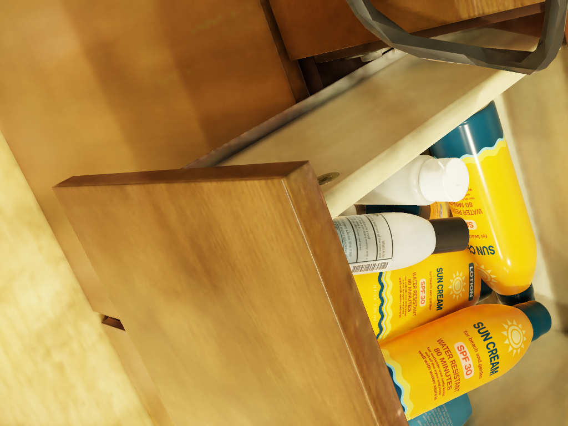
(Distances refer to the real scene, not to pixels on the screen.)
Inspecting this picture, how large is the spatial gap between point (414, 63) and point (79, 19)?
425mm

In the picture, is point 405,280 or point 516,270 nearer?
point 405,280

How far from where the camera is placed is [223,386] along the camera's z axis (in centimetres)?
36.6

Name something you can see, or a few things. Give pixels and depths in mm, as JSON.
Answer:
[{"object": "orange bottle", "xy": [470, 344], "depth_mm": 482}, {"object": "white bottle", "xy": [395, 242], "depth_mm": 436}]

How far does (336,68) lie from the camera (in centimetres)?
55.2

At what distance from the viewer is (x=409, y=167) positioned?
0.445m

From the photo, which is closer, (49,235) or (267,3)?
(267,3)

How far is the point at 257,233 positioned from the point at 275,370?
83mm

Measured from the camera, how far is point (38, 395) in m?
1.144

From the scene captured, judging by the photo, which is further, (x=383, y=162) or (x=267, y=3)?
(x=267, y=3)

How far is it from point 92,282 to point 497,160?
0.808 meters

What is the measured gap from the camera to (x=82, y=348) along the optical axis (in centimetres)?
119.5

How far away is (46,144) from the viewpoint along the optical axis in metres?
0.973

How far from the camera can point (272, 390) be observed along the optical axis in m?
0.324

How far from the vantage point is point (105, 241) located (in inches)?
15.14

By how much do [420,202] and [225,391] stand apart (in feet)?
0.608

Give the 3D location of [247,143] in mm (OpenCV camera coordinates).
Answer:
(-24, -45, 423)

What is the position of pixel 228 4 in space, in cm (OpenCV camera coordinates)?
(-4.6, -17.3, 54.2)
